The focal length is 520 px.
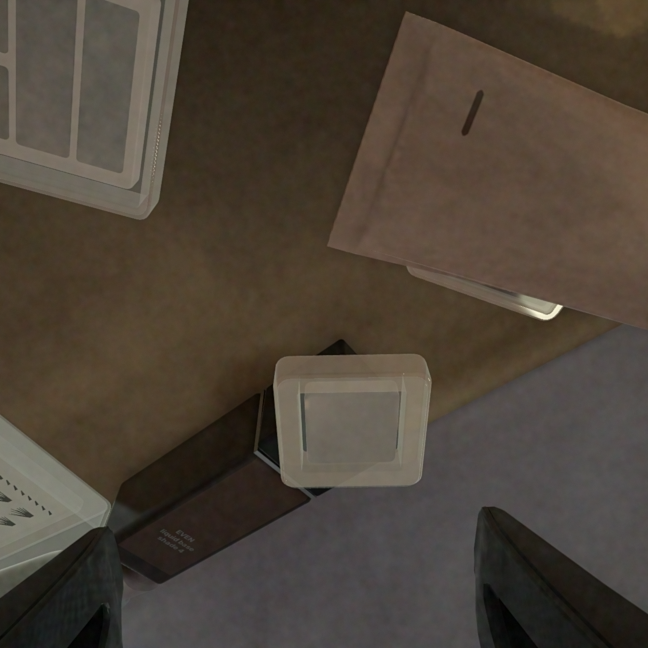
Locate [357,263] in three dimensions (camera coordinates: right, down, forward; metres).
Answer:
(0.010, -0.019, 0.164)

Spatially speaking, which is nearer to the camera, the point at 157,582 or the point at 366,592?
the point at 366,592

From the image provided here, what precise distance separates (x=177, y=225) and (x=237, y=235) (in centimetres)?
1.8

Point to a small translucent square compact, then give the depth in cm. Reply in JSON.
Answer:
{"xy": [350, 398], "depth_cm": 14.0}

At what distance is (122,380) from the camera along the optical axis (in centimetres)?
18.7

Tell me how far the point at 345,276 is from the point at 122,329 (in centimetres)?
7.7

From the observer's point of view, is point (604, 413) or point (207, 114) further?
point (604, 413)

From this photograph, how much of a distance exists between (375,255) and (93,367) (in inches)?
4.44

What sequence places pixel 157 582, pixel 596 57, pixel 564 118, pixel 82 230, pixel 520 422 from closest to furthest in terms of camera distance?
pixel 564 118
pixel 596 57
pixel 82 230
pixel 520 422
pixel 157 582

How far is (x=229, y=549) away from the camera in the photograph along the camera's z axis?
222mm

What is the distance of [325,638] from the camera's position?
0.166m

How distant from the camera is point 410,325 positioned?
17.7 cm

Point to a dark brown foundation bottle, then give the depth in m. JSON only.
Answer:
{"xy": [181, 503], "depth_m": 0.175}

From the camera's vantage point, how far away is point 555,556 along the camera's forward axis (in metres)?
0.075

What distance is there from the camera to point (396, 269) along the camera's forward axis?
0.543 ft

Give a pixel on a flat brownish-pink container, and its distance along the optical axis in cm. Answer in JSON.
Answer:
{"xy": [475, 125], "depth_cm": 11.1}

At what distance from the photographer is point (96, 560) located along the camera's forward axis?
0.083 metres

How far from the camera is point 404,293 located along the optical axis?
0.559 feet

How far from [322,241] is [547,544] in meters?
0.106

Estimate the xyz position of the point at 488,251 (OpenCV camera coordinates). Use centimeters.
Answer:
(3.9, -1.7, 12.4)
